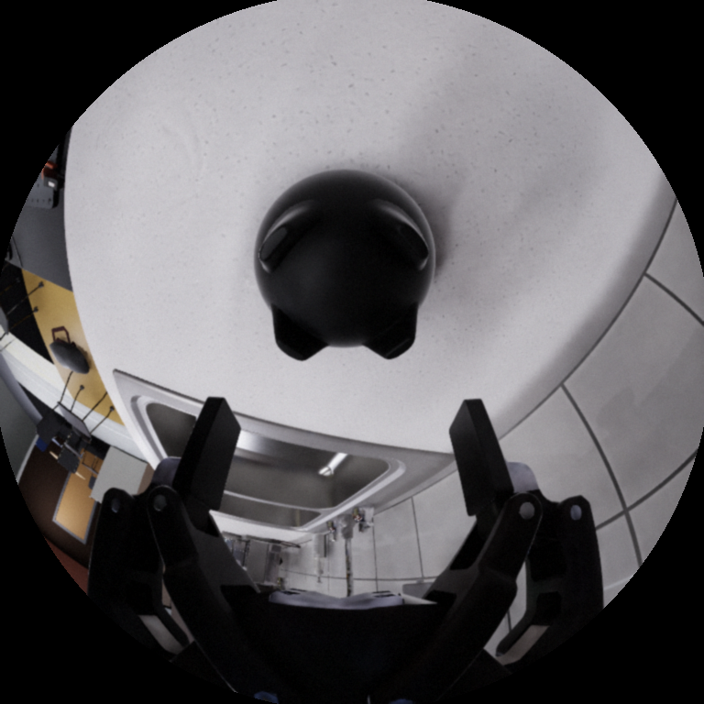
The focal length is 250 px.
Along the camera's viewing axis, the point at [400, 270] is 11.3 cm out.
As far as I can tell, the soap dispenser @ [321, 544] is 77.7 cm from the camera.
The camera is separated from the point at [222, 157] by 10.8 cm.
